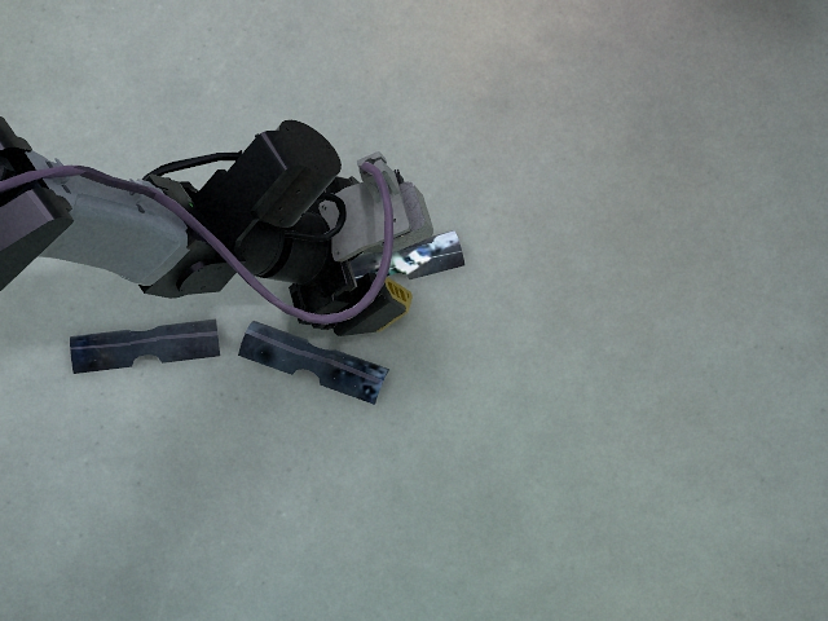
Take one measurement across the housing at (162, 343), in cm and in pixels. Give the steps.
True span ≈ 11.8 cm
Edges: (71, 355), (218, 337)
Apparent span = √((218 − 71)² + (355 − 337)²) = 148 px
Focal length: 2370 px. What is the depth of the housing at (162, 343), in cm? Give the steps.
Depth = focal length × true span ÷ apparent span = 2370 × 11.8 ÷ 148 = 189.0 cm
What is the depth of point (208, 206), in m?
1.759
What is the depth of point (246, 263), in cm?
178.5
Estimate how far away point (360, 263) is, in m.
1.924
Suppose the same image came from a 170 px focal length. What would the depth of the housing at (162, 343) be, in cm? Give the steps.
Depth = focal length × true span ÷ apparent span = 170 × 11.8 ÷ 148 = 13.6 cm
